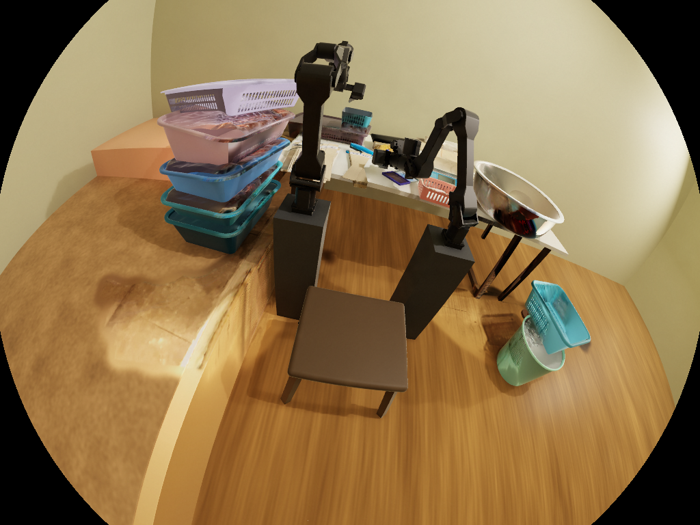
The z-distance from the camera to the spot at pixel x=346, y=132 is 104.3 centimetres.
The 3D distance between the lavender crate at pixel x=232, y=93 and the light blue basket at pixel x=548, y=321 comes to 131.6 centimetres.
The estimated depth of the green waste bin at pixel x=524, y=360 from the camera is 79.2 centimetres.
